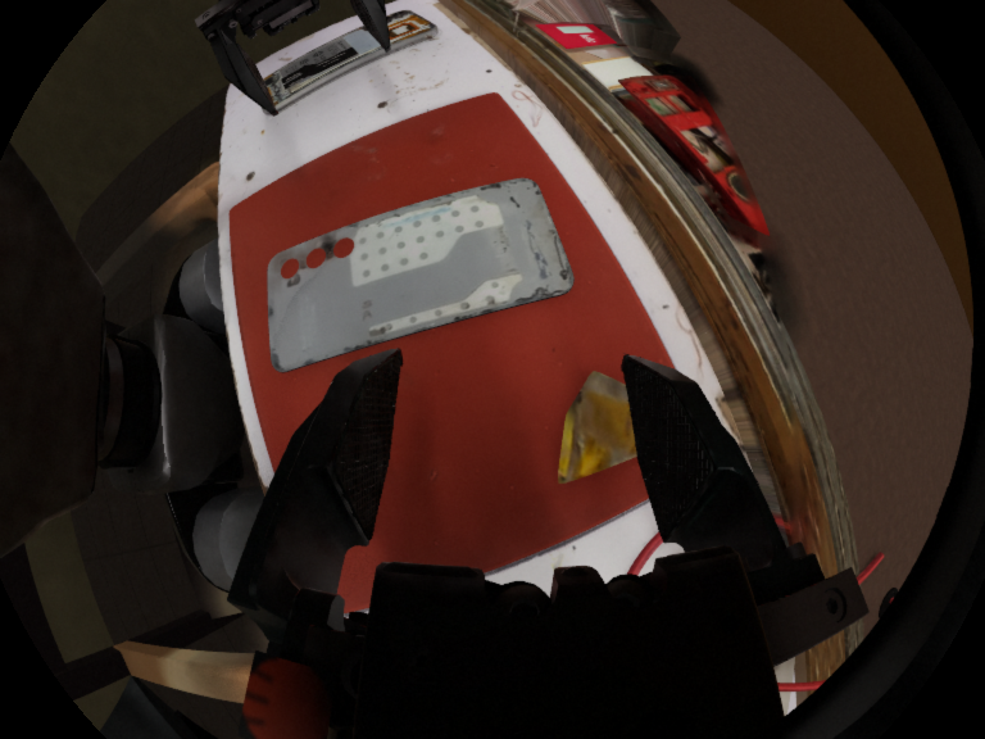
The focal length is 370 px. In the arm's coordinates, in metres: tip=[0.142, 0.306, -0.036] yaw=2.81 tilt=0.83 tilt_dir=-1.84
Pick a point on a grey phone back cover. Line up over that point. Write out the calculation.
Grey phone back cover: at (434, 244)
Going straight down, the gripper lands at: (510, 386)
Error right in the image ≈ -0.039 m
Error up in the image ≈ 0.071 m
Image right, in the arm's axes = (cos(yaw), sin(yaw)) = (cos(2.81), sin(2.81)) = (-0.946, 0.326)
Image up, in the arm's axes = (-sin(yaw), cos(yaw)) = (-0.326, -0.946)
Move = error right × image right + error up × image up = -0.039 × (-0.946, 0.326) + 0.071 × (-0.326, -0.946) = (0.014, -0.080) m
Goal = tip + move = (0.142, 0.306) + (0.014, -0.080) = (0.156, 0.226) m
Length of the move = √(0.014² + (-0.080)²) = 0.081 m
Lined up to begin with (within 0.02 m)? 0.081 ≥ 0.02, so no
